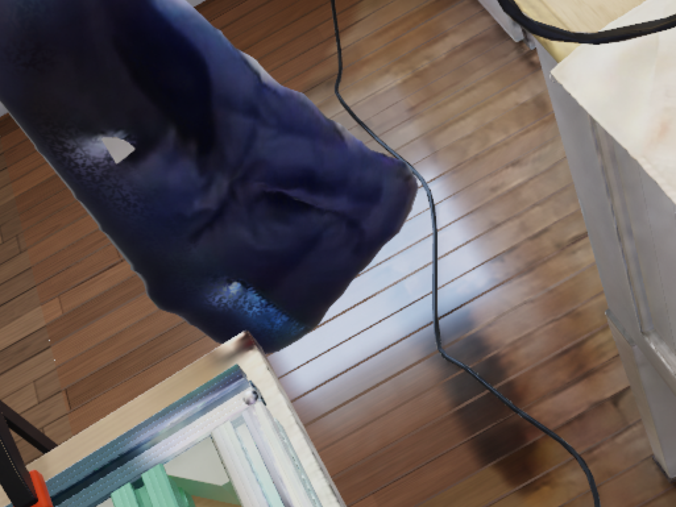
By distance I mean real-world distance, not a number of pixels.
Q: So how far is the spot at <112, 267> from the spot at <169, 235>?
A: 1.37m
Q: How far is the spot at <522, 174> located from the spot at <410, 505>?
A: 0.64m
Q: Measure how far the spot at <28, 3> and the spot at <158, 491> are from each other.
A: 0.30m
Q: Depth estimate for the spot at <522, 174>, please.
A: 1.87m
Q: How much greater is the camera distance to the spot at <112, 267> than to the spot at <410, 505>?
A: 0.54m
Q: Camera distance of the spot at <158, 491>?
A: 0.64m
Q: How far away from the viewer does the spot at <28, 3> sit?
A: 0.62m
